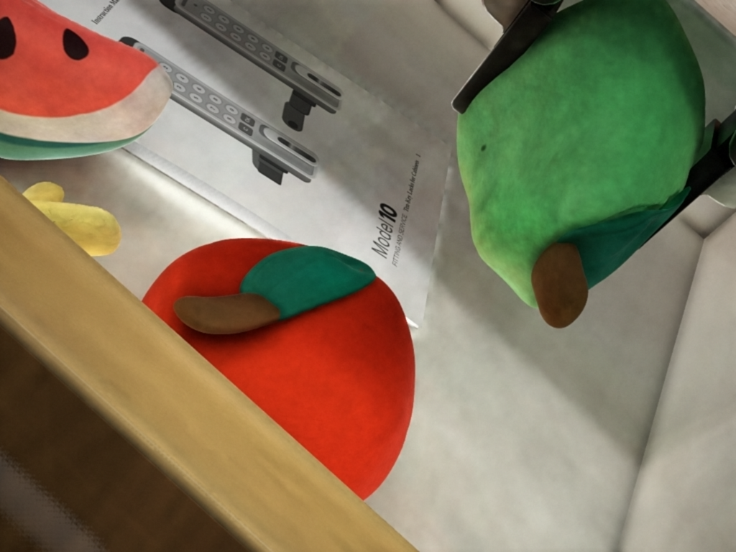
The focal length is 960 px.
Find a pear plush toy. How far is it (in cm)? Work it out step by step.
Location: (600, 145)
Edge pixels: (479, 254), (688, 41)
Apparent size = sqrt((688 - 479)**2 + (254 - 41)**2) = 298 px
True size ~ 7.4 cm
Depth = focal length * true size / apparent size = 960 * 7.4 / 298 = 23.8 cm
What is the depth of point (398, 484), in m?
0.320
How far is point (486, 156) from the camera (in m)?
0.250
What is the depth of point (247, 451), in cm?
13.0
